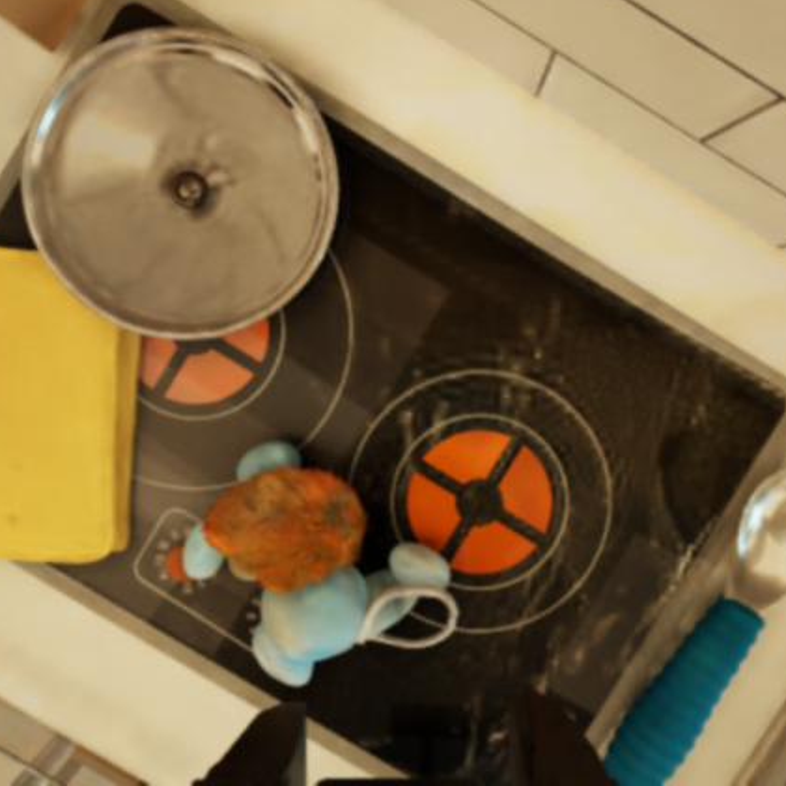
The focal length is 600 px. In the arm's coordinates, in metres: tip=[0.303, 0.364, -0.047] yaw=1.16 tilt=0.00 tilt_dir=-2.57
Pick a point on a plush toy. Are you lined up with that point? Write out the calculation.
Plush toy: at (305, 549)
Going straight down, the gripper lands at: (413, 644)
Offset right in the image ≈ -0.031 m
Offset up in the image ≈ 0.041 m
Image right, in the arm's axes = (cos(yaw), sin(yaw)) = (cos(1.16), sin(1.16)) = (0.399, 0.917)
Image up, in the arm's axes = (-sin(yaw), cos(yaw)) = (-0.917, 0.399)
Move = offset right × image right + offset up × image up = -0.031 × (0.399, 0.917) + 0.041 × (-0.917, 0.399) = (-0.050, -0.012) m
Goal = tip + move = (0.303, 0.364) + (-0.050, -0.012) = (0.253, 0.352) m
Length of the move = √((-0.050)² + (-0.012)²) = 0.051 m
Lined up (within 0.02 m)? 0.051 ≥ 0.02, so no
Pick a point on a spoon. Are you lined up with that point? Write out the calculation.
Spoon: at (661, 730)
Going straight down, the gripper lands at: (413, 644)
Offset right in the image ≈ 0.082 m
Offset up in the image ≈ -0.029 m
Image right, in the arm's axes = (cos(yaw), sin(yaw)) = (cos(1.16), sin(1.16)) = (0.399, 0.917)
Image up, in the arm's axes = (-sin(yaw), cos(yaw)) = (-0.917, 0.399)
Move = offset right × image right + offset up × image up = 0.082 × (0.399, 0.917) + (-0.029) × (-0.917, 0.399) = (0.059, 0.064) m
Goal = tip + move = (0.303, 0.364) + (0.059, 0.064) = (0.362, 0.428) m
Length of the move = √(0.059² + 0.064²) = 0.087 m
Lined up (within 0.02 m)? 0.087 ≥ 0.02, so no
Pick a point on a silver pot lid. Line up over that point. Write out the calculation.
Silver pot lid: at (152, 137)
Going straight down, the gripper lands at: (413, 644)
Offset right in the image ≈ -0.084 m
Offset up in the image ≈ 0.165 m
Image right, in the arm's axes = (cos(yaw), sin(yaw)) = (cos(1.16), sin(1.16)) = (0.399, 0.917)
Image up, in the arm's axes = (-sin(yaw), cos(yaw)) = (-0.917, 0.399)
Move = offset right × image right + offset up × image up = -0.084 × (0.399, 0.917) + 0.165 × (-0.917, 0.399) = (-0.185, -0.011) m
Goal = tip + move = (0.303, 0.364) + (-0.185, -0.011) = (0.118, 0.353) m
Length of the move = √((-0.185)² + (-0.011)²) = 0.185 m
Lined up before the move (within 0.02 m)? 0.185 ≥ 0.02, so no
